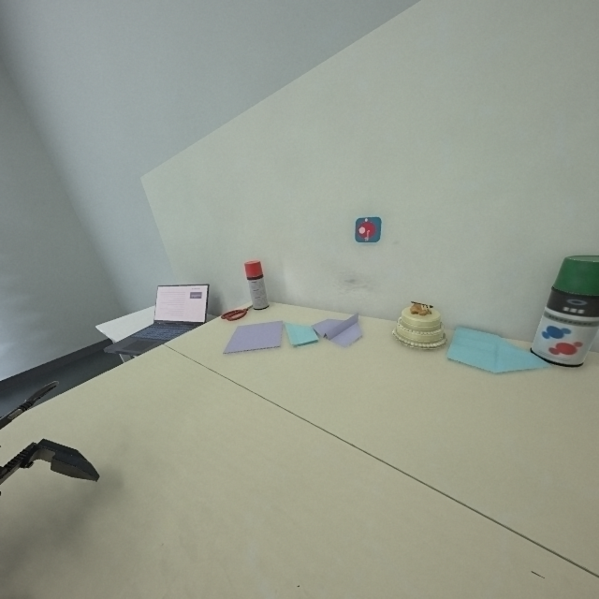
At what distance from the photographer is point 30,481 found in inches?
10.86

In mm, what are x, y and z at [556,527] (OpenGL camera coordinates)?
(236, -209, -183)

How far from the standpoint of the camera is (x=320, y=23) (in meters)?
0.430

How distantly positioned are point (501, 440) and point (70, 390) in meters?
0.795

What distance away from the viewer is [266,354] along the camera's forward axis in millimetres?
487

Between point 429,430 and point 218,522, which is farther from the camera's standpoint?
point 429,430

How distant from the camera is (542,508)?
0.638 ft

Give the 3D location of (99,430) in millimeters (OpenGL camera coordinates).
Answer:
(-340, -224, -339)

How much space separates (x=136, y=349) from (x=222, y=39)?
1.098m

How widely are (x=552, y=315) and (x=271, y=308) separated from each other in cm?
68.2

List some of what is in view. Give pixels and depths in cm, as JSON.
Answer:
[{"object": "spray can", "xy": [572, 343], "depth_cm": 33.1}, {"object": "pale yellow cake-shaped ornament", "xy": [418, 320], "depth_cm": 42.9}, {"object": "purple folded paper", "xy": [345, 329], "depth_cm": 54.3}, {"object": "flat purple paper", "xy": [259, 338], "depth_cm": 55.3}, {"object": "light blue folded paper", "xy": [474, 343], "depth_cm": 42.6}]

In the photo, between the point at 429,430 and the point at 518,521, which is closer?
the point at 518,521

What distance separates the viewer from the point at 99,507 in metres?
0.238

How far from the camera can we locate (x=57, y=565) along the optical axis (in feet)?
0.650

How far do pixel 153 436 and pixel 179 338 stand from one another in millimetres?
349

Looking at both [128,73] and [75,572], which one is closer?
[75,572]

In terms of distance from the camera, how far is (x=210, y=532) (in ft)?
0.680

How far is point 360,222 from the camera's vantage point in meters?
0.525
